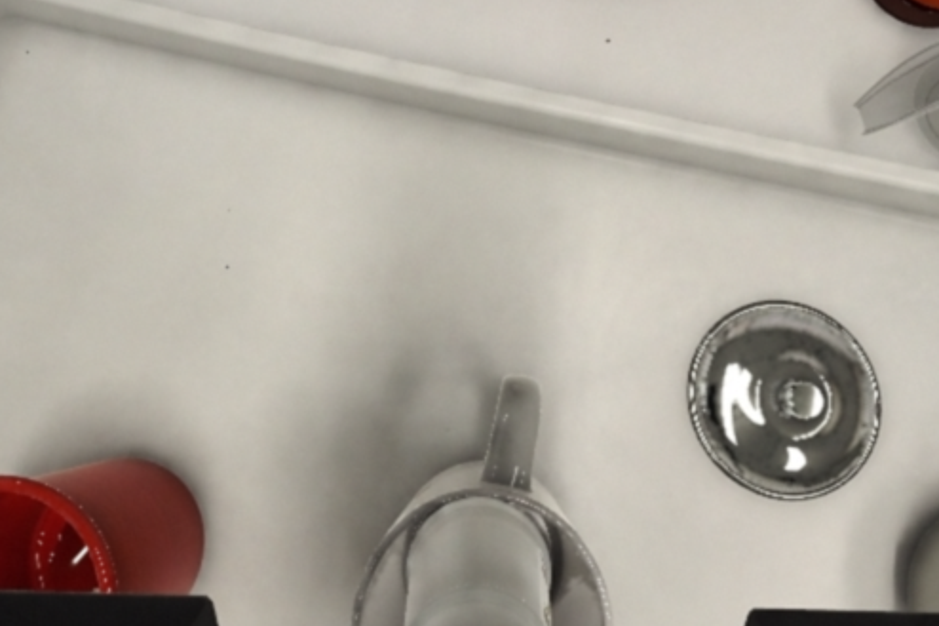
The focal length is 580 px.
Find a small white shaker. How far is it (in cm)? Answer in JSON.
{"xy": [453, 592], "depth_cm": 13.7}
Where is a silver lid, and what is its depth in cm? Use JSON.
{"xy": [787, 442], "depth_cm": 27.1}
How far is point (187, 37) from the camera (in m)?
0.295
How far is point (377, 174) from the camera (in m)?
0.304
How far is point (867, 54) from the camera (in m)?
0.326
